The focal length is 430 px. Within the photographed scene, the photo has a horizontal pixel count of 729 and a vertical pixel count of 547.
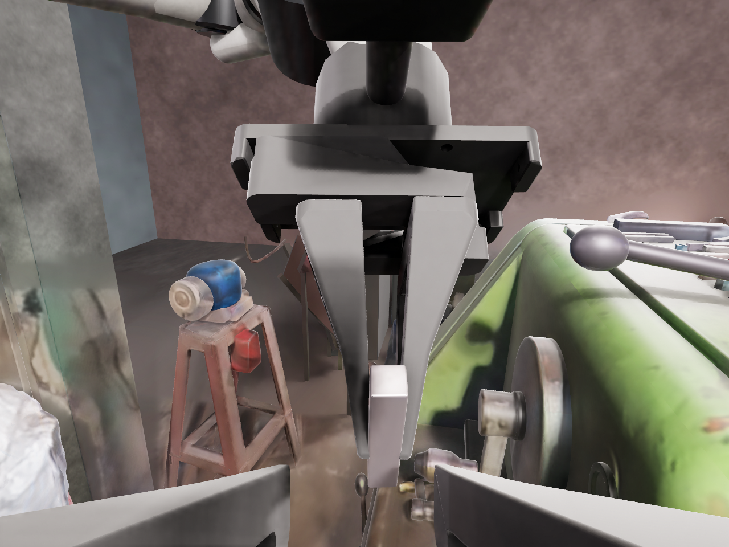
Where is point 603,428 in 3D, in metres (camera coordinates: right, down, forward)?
(0.168, 0.109, 0.304)

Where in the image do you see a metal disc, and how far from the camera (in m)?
[512,423], 0.438 m

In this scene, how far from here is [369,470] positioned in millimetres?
136

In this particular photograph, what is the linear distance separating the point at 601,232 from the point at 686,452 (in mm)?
148

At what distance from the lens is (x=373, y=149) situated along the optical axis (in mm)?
138

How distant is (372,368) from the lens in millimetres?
115

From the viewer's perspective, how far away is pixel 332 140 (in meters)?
0.14

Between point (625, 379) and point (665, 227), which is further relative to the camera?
point (665, 227)

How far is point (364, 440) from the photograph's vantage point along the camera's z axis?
0.13 m

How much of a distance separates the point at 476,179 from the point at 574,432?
11.70 inches

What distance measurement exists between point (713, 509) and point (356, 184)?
0.734 ft

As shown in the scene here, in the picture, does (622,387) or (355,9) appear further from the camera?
(622,387)

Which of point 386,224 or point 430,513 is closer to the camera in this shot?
point 386,224

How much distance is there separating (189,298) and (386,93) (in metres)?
1.23

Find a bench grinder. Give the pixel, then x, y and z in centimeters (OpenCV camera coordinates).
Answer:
[200, 292], at (-47.4, 5.3, 124.2)

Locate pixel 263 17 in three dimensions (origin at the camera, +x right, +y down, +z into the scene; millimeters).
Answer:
(-46, -117, 198)

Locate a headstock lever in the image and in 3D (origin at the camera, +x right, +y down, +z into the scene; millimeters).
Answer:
(614, 249), at (175, -17, 302)

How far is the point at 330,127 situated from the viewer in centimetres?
14.1

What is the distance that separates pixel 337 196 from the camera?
0.428ft

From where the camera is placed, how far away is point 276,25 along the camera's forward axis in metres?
0.19
